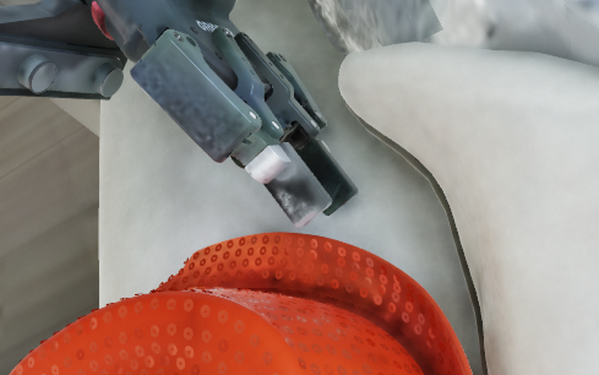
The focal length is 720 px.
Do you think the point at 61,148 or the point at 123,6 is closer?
the point at 123,6

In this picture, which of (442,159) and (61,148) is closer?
(442,159)

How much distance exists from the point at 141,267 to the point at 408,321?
0.606 feet

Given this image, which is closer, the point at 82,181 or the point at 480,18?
the point at 480,18

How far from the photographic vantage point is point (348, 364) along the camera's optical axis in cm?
26.7

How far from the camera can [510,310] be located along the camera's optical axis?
0.894 ft

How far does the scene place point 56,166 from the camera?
4.214ft

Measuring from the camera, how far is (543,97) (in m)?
0.26

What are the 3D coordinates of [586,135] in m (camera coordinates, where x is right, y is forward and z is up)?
(0.098, 0.252, 0.018)

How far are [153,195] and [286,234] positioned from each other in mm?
122

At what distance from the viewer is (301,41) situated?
46.0 centimetres

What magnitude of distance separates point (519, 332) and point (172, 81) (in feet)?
0.58

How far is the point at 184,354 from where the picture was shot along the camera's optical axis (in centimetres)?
27.4

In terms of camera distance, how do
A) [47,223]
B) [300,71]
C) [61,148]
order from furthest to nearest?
[61,148] → [47,223] → [300,71]

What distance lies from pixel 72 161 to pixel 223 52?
0.98 meters

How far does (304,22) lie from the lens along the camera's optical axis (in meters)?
0.47

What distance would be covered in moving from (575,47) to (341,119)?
0.18m

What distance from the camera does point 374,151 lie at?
40.4cm

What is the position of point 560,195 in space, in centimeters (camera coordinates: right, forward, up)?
(9.2, 26.1, -0.3)

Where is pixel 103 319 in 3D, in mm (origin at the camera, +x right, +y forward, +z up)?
(-81, 294, -54)

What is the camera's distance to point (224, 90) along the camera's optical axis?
12.60 inches

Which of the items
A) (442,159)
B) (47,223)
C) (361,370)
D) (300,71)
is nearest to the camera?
(361,370)

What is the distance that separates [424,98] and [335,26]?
81 millimetres
